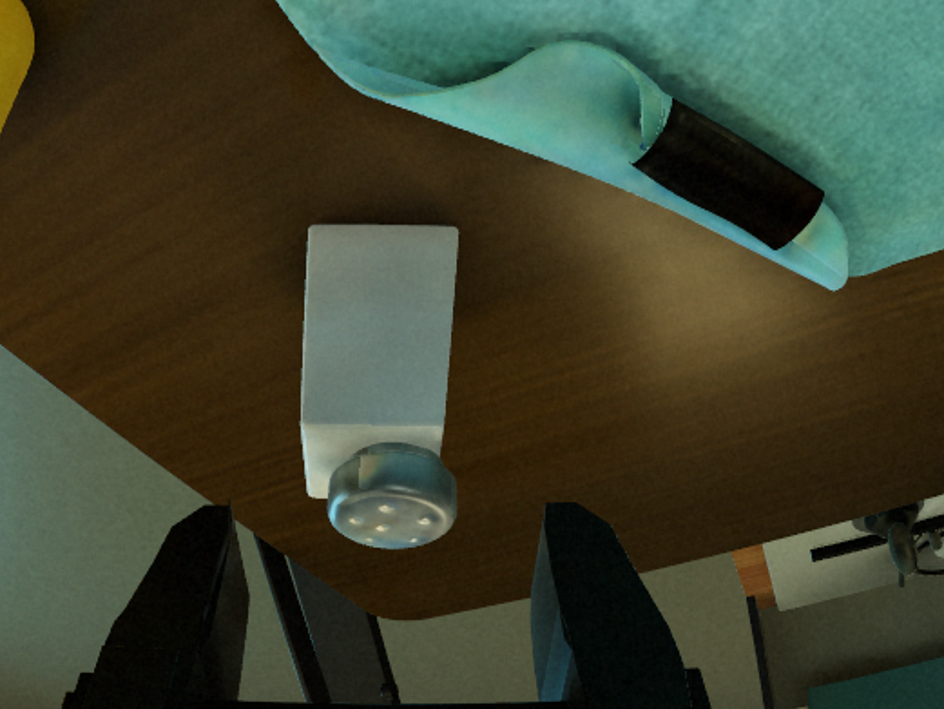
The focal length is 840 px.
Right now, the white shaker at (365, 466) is 2 cm from the gripper tips.
